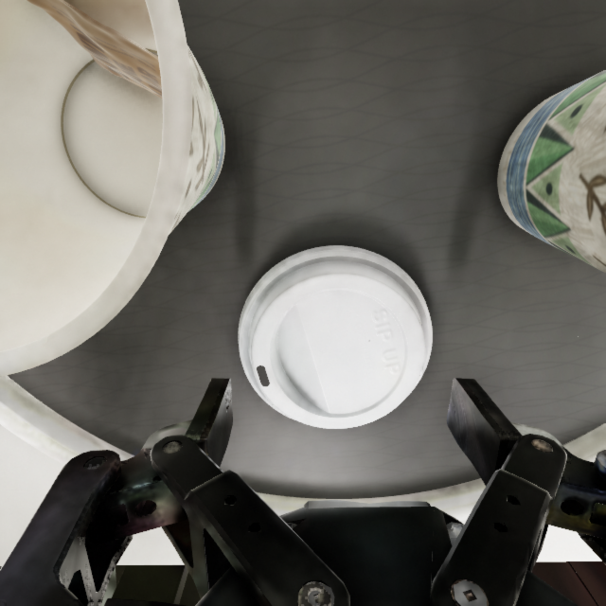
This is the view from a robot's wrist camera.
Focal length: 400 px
Question: From the tips of the fingers, how far forward along the approach axis is the white lid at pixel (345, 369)?
Answer: 0.010 metres.

Question: Where does the white lid sit laterally compared with the fingertips?
Answer: Right: 0.004 metres.

Question: Does the direction the gripper faces take it within 0.05 metres of the spot at pixel (305, 131)?
Answer: No.

Question: I need the distance from the fingertips to the spot at pixel (433, 457).
Answer: 0.086 metres.

Question: In the wrist camera image, what side-to-side and up-down translation aligns the tool tip with the spot at pixel (130, 156)?
Answer: Left: 0.081 metres, then up: 0.089 metres.

Question: fingertips to the spot at pixel (305, 131), forward component along the tool axis only?
Answer: 0.025 metres.

